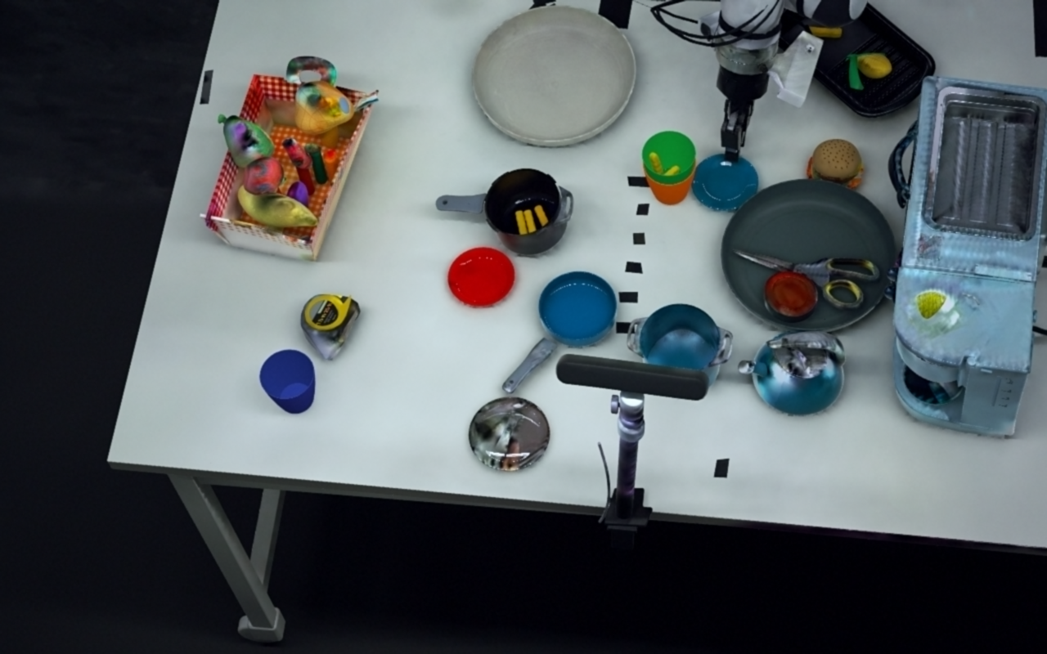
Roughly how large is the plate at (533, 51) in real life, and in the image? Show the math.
Physical size ~ 25.0 cm
Edges: (472, 75), (635, 75)
Apparent size = 635 - 472 = 163 px
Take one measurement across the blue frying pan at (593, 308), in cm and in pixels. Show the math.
Physical size ~ 11.2 cm
Edges: (539, 309), (616, 309)
Apparent size = 616 - 539 = 77 px
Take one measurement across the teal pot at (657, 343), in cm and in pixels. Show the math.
Physical size ~ 14.7 cm
Edges: (632, 321), (730, 356)
Apparent size = sqrt((730 - 632)**2 + (356 - 321)**2) = 104 px
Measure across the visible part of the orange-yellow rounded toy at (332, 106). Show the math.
Physical size ~ 8.2 cm
Edges: (306, 82), (347, 120)
Apparent size = sqrt((347 - 306)**2 + (120 - 82)**2) = 56 px
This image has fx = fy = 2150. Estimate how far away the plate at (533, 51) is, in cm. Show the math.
Distance = focal length * physical size / apparent size = 2150 * 25.0 / 163 = 329.8 cm
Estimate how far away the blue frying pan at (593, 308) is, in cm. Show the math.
Distance = focal length * physical size / apparent size = 2150 * 11.2 / 77 = 312.7 cm
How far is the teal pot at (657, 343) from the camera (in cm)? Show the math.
Distance = focal length * physical size / apparent size = 2150 * 14.7 / 104 = 303.9 cm
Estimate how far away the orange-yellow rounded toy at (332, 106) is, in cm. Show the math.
Distance = focal length * physical size / apparent size = 2150 * 8.2 / 56 = 314.8 cm
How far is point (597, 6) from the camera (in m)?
3.358
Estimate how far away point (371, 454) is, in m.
3.027
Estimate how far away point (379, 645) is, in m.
3.703
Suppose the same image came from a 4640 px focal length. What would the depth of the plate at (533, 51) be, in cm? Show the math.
Distance = focal length * physical size / apparent size = 4640 * 25.0 / 163 = 711.7 cm
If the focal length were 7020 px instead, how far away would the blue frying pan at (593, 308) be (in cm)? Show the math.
Distance = focal length * physical size / apparent size = 7020 * 11.2 / 77 = 1021.1 cm
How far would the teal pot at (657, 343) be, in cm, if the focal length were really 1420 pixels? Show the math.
Distance = focal length * physical size / apparent size = 1420 * 14.7 / 104 = 200.7 cm
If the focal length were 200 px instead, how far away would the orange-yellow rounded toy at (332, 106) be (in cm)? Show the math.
Distance = focal length * physical size / apparent size = 200 * 8.2 / 56 = 29.3 cm
